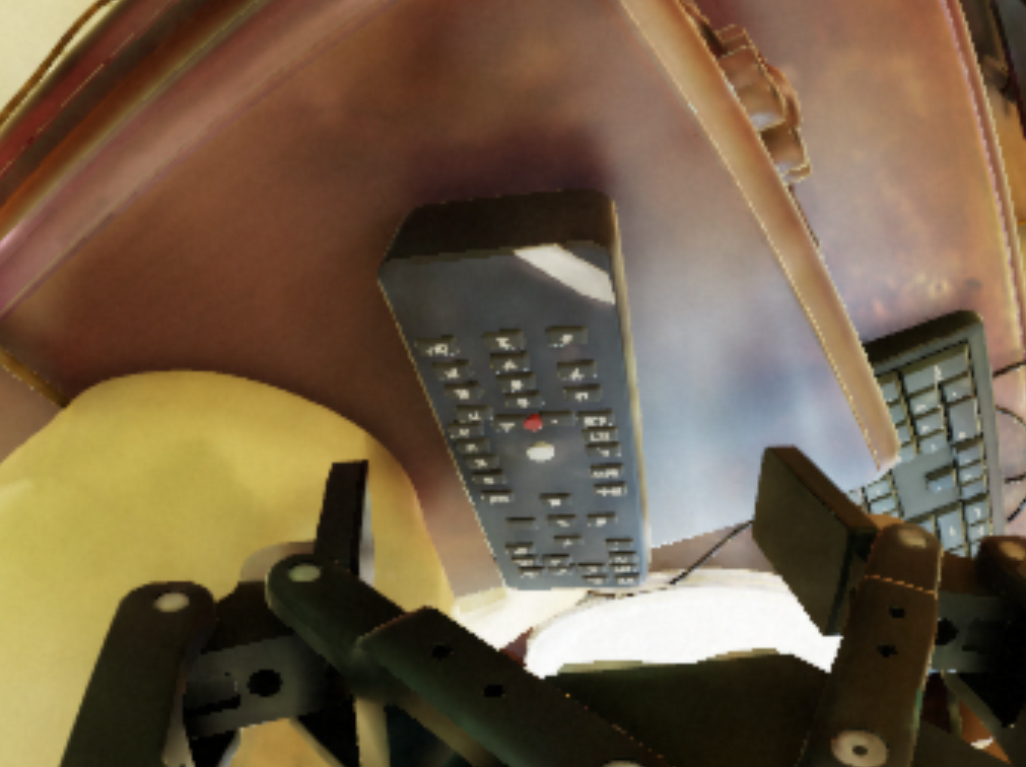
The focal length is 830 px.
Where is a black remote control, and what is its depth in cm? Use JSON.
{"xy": [488, 272], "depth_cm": 17.5}
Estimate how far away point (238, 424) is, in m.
0.231
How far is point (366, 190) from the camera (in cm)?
18.9
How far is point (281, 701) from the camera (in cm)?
11.6
